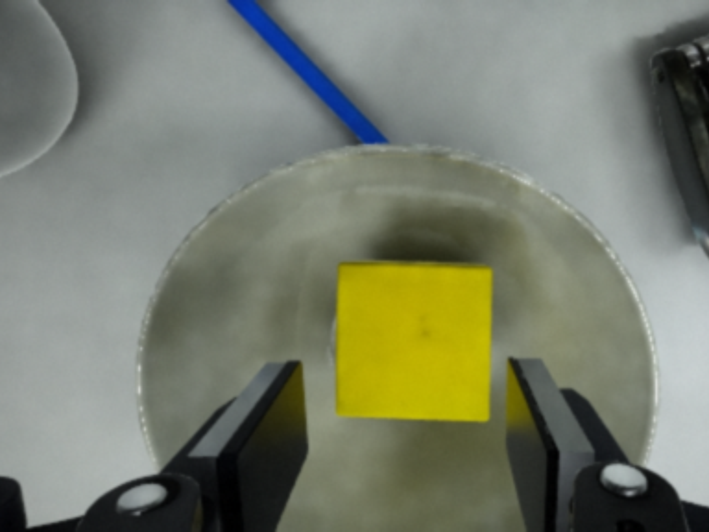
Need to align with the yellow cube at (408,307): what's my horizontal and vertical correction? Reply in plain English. Shift it 0.3 cm to the left and 0.5 cm up.
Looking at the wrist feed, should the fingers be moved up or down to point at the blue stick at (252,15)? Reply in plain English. The answer is up.
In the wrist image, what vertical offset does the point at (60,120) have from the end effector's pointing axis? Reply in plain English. Jog 6.6 cm up.
